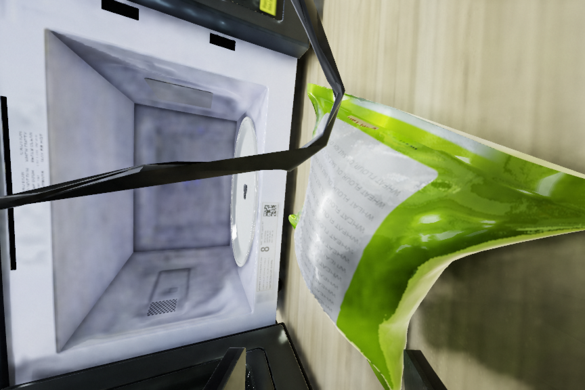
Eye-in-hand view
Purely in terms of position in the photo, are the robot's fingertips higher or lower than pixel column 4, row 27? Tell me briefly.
The robot's fingertips are lower in the photo.
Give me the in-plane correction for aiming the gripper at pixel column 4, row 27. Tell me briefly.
Just 23.3 cm left and 20.7 cm up.
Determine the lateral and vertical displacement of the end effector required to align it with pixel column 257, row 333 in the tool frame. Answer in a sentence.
The gripper should go 7.6 cm left and 7.1 cm down.
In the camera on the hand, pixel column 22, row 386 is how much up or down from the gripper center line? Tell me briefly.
Around 6.8 cm down, I think.
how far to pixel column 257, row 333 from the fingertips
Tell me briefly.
About 19.0 cm from pixel column 257, row 333.
